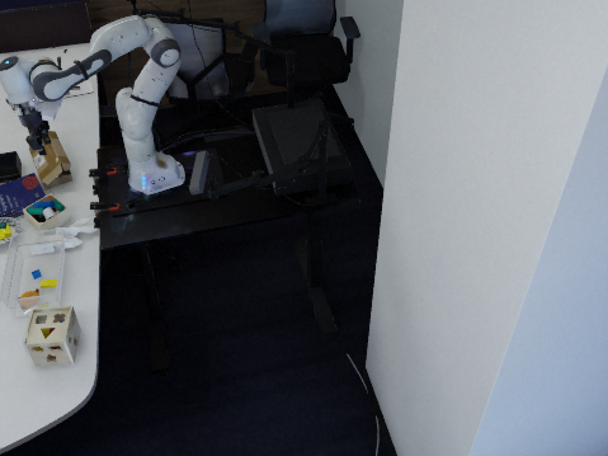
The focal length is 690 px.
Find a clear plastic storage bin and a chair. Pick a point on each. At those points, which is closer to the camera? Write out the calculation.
Clear plastic storage bin: at (55, 259), depth ≈ 271.6 cm
Chair: at (324, 70), depth ≈ 402.7 cm
Depths: 271.6 < 402.7
Answer: clear plastic storage bin
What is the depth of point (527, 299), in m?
1.520
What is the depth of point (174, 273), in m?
3.608
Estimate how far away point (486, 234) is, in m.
1.651
